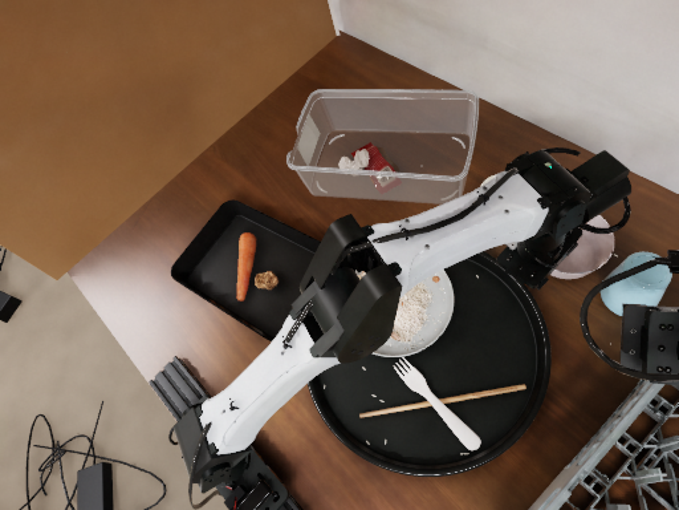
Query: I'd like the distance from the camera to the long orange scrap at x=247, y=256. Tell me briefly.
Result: 84.9 cm or so.
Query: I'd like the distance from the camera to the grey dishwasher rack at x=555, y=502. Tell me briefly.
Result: 52.2 cm or so.
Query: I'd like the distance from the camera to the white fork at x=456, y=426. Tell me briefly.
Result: 66.1 cm or so.
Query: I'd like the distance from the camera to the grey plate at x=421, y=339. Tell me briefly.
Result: 73.0 cm or so.
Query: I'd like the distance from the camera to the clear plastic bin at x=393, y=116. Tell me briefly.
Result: 90.6 cm or so.
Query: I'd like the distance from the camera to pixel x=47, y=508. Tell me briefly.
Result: 151.4 cm or so.
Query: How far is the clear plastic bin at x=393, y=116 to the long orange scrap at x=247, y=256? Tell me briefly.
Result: It comes to 38.0 cm.
